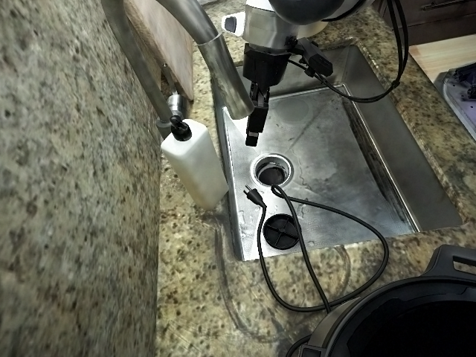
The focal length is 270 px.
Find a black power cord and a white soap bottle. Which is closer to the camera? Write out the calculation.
Black power cord: at (259, 199), depth ≈ 50.0 cm
White soap bottle: at (207, 184), depth ≈ 44.3 cm
Compare the depths: 44.3 < 50.0
Closer: white soap bottle
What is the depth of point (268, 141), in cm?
75.8
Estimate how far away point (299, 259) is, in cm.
43.5
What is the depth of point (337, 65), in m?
0.767
